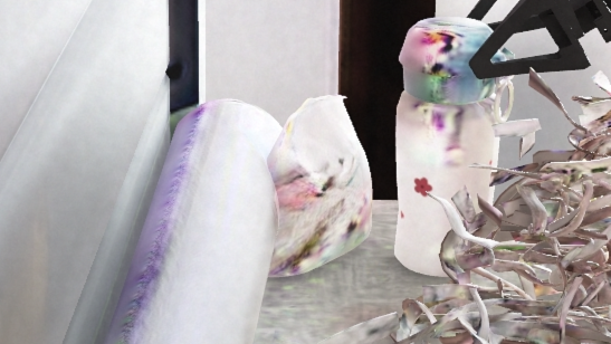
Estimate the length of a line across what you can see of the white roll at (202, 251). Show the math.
Physical size ~ 8.9 cm
Edge pixels: (141, 230), (267, 273)
Apparent size = sqrt((267 - 141)**2 + (273 - 230)**2) = 133 px
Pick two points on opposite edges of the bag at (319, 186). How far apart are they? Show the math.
Physical size ~ 12.5 cm
Edge pixels: (318, 97), (320, 265)
Apparent size = sqrt((320 - 318)**2 + (265 - 97)**2) = 168 px
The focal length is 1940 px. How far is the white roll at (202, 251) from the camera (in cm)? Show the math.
Depth = focal length * physical size / apparent size = 1940 * 8.9 / 133 = 129.8 cm
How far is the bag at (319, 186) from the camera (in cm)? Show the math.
Depth = focal length * physical size / apparent size = 1940 * 12.5 / 168 = 144.3 cm
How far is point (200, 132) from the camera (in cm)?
144.9
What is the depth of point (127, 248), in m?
1.285
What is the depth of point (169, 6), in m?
1.489
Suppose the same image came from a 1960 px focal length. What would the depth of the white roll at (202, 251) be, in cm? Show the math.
Depth = focal length * physical size / apparent size = 1960 * 8.9 / 133 = 131.2 cm
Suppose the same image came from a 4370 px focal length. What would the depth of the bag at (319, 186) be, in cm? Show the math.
Depth = focal length * physical size / apparent size = 4370 * 12.5 / 168 = 325.1 cm
